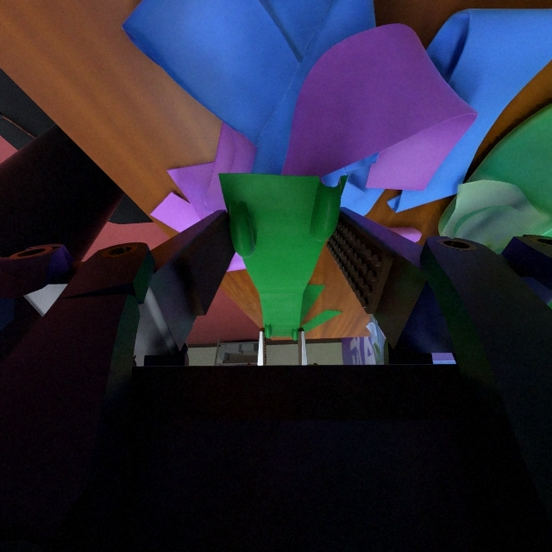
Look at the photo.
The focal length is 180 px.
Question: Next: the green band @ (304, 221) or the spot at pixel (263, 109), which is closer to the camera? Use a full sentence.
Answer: Between the spot at pixel (263, 109) and the green band @ (304, 221), the nearer to the camera turns out to be the green band @ (304, 221).

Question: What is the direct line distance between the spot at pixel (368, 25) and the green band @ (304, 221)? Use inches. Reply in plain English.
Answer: Straight-line distance, the spot at pixel (368, 25) to the green band @ (304, 221): 4.2 inches.

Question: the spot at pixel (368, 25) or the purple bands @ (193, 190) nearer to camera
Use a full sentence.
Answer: Comparing how far the spot at pixel (368, 25) and the purple bands @ (193, 190) are from the camera, the nearer is the spot at pixel (368, 25).

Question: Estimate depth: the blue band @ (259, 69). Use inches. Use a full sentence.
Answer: From the viewpoint of this photo, the blue band @ (259, 69) is 4.1 inches away.

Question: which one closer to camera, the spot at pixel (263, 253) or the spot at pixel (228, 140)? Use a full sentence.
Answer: Weighing the spot at pixel (263, 253) against the spot at pixel (228, 140) for camera distance, the nearer is the spot at pixel (263, 253).

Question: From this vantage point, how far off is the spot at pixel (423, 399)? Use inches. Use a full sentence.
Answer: The distance from the camera to the spot at pixel (423, 399) is 0.7 inches.

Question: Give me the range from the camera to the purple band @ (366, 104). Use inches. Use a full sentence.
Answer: Along the camera's viewing axis, the purple band @ (366, 104) is 3.8 inches out.

